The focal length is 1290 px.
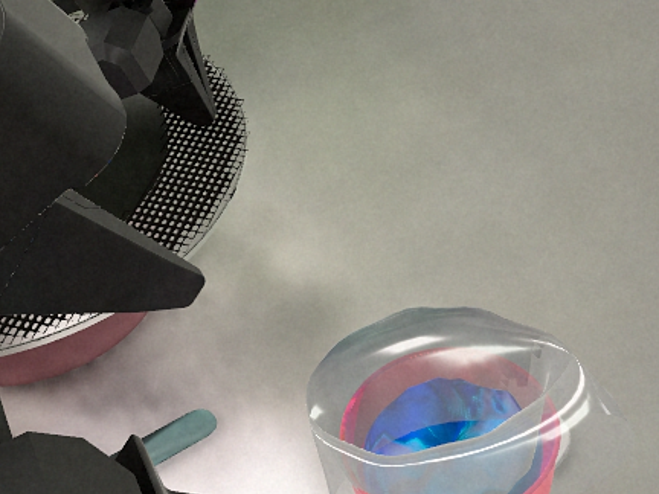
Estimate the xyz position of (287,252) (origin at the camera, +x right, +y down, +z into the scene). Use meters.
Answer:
(-0.025, 0.003, 0.778)

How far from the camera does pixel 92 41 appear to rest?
1.930ft

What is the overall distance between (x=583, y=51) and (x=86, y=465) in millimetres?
735

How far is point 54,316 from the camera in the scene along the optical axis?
2.029 ft

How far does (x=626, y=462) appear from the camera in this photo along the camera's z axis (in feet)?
2.127

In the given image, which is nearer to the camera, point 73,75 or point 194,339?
point 73,75

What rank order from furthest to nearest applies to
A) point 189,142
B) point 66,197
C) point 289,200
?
point 289,200 → point 189,142 → point 66,197

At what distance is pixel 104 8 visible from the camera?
63.4 centimetres

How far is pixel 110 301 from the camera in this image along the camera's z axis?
34.5 cm

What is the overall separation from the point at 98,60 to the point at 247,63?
346 millimetres

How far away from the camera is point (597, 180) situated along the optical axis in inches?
31.54

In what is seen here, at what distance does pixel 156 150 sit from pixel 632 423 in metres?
0.292

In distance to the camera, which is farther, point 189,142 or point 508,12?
point 508,12

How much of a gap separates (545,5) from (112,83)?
45.2 centimetres

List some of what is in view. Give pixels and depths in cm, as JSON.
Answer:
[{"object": "piping bag", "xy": [385, 391], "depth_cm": 48.3}, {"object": "black mesh disc", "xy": [142, 176], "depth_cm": 68.8}, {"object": "red handled spatula", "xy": [200, 427], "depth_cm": 68.5}]

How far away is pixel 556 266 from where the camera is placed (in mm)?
751

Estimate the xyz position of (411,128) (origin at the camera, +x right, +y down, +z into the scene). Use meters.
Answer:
(0.054, -0.079, 0.853)

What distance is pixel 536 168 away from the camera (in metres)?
0.814
